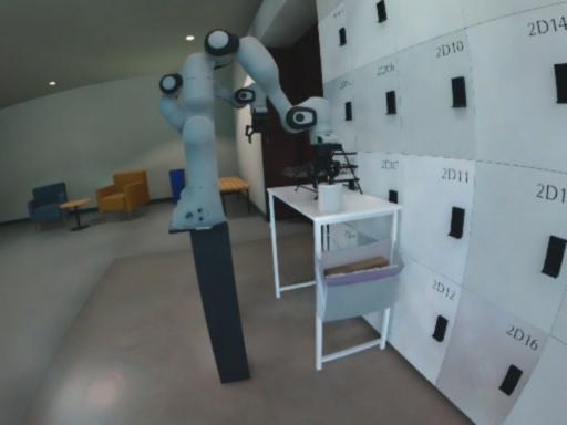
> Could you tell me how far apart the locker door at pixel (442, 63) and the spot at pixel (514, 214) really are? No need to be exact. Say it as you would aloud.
Fifty-five centimetres
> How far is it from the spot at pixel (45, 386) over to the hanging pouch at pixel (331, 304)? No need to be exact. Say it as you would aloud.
One hundred fifty-two centimetres
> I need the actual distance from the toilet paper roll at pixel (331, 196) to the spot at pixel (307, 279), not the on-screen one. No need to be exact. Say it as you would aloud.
One hundred twenty-seven centimetres
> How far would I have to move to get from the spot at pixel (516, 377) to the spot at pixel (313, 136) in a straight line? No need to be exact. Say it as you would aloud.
One hundred nine centimetres
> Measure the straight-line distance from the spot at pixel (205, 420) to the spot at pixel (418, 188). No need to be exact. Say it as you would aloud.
One hundred twenty-eight centimetres
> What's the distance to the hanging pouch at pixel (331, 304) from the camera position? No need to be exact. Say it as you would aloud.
One hundred five centimetres
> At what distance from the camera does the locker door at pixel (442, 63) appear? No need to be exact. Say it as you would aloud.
Eighty centimetres
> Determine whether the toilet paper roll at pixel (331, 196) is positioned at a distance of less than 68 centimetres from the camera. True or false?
False
